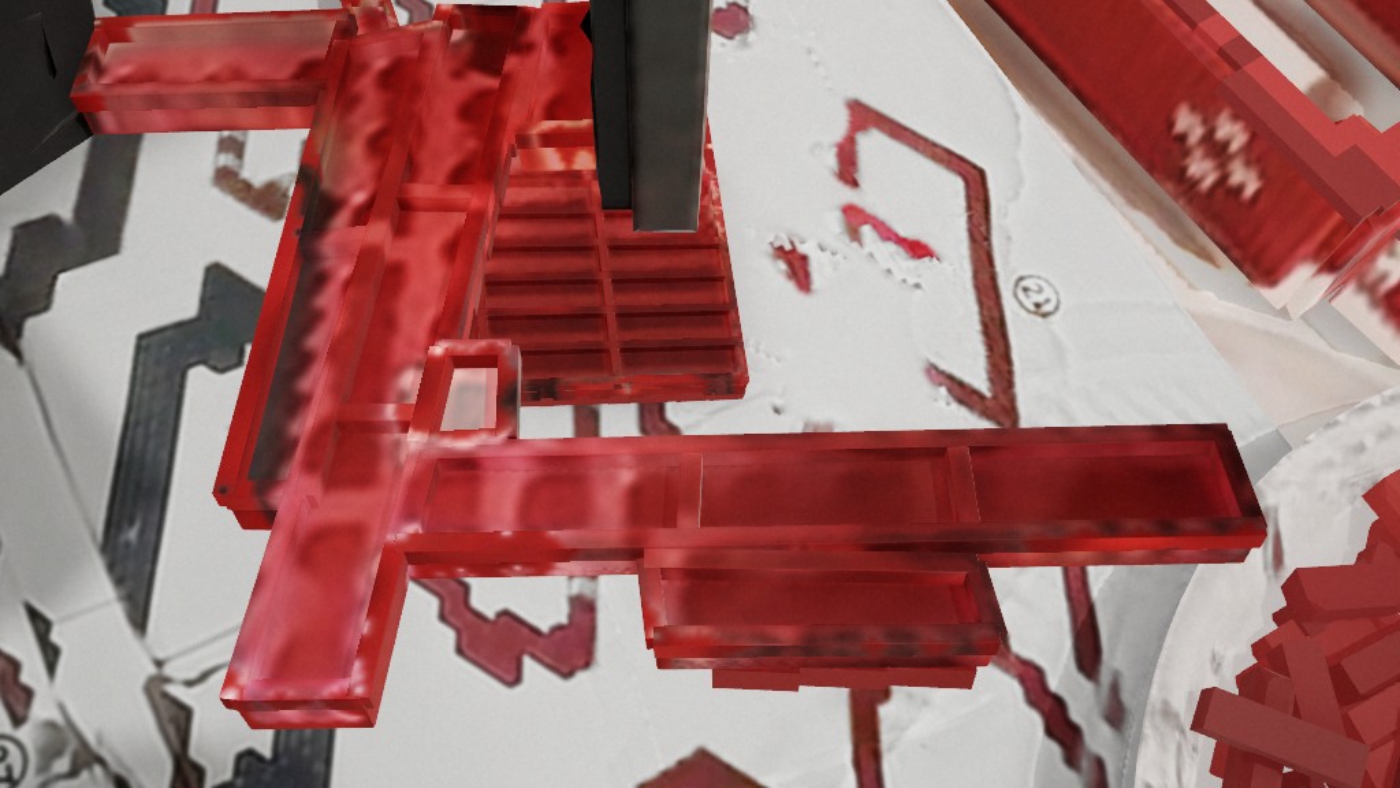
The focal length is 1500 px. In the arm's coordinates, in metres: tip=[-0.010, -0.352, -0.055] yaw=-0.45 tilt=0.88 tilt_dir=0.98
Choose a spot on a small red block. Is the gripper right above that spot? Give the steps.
Small red block: pixel (1315, 754)
Spot straight below the gripper: (681, 585)
Offset right in the image ≈ 0.095 m
Offset up in the image ≈ 0.020 m, after correcting for the viewing angle (in raw pixels, the point is below the landing spot)
Image right, in the arm's axes = (cos(yaw), sin(yaw)) = (cos(-0.45), sin(-0.45)) = (0.900, -0.435)
Image up, in the arm's axes = (-sin(yaw), cos(yaw)) = (0.435, 0.900)
Move = offset right × image right + offset up × image up = 0.095 × (0.900, -0.435) + 0.020 × (0.435, 0.900) = (0.094, -0.023) m
Goal = tip + move = (-0.010, -0.352) + (0.094, -0.023) = (0.084, -0.375) m
Distance to move = √(0.094² + (-0.023)²) = 0.097 m
Lined up (within 0.02 m)? 0.097 ≥ 0.02, so no
